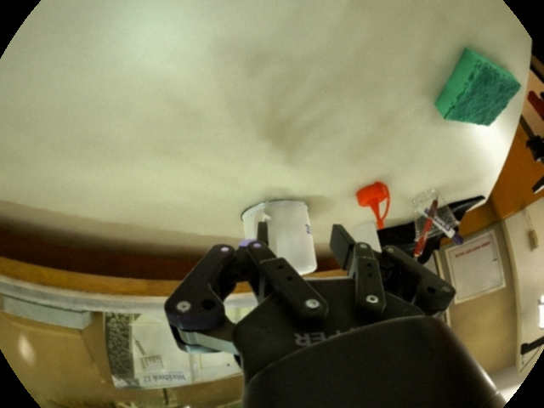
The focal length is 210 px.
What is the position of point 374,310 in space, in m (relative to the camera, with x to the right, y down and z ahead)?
(0.039, 0.041, 0.067)

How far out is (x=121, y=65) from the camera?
7.5 centimetres

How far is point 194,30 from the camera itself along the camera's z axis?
0.071m

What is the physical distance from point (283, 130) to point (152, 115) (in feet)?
0.302

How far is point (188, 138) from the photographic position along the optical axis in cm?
14.1

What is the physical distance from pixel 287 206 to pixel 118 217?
9.09 inches

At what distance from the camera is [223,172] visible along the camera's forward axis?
0.188 metres

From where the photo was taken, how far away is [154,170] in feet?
0.545

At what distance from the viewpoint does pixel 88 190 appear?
16.9cm

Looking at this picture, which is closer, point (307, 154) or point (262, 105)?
point (262, 105)

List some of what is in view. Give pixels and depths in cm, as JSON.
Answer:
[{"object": "red cap", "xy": [376, 191], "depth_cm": 24.6}, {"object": "green sponge", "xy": [478, 103], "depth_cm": 9.5}, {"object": "clear plastic cup", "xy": [432, 212], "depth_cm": 28.1}]

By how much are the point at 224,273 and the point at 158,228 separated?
234 mm

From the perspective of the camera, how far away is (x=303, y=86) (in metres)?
0.113

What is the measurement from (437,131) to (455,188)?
0.876 ft

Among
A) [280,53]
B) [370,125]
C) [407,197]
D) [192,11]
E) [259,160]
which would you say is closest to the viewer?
[192,11]

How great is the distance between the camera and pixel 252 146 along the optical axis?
161mm

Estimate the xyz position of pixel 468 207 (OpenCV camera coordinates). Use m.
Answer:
(0.604, 0.012, 0.454)

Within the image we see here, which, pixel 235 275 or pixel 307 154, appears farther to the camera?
pixel 307 154
